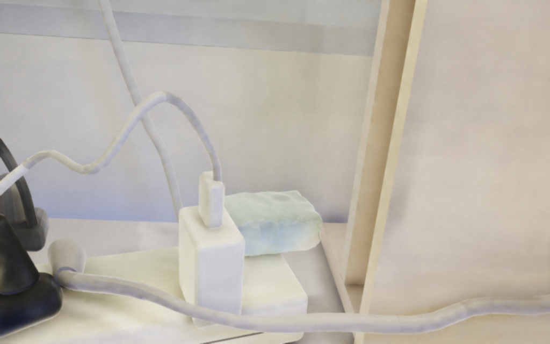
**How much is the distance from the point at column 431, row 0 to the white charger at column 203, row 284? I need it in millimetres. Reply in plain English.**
A straight line from the point at column 431, row 0 to the white charger at column 203, row 284 would be 146 mm long.

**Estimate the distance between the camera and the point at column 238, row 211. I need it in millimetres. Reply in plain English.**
The point at column 238, row 211 sits 273 mm from the camera.

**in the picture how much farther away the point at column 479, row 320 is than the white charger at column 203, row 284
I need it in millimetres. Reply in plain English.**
The point at column 479, row 320 is farther from the camera than the white charger at column 203, row 284 by 40 mm.

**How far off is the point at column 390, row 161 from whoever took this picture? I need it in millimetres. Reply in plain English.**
The estimated depth of the point at column 390, row 161 from the camera is 219 mm.

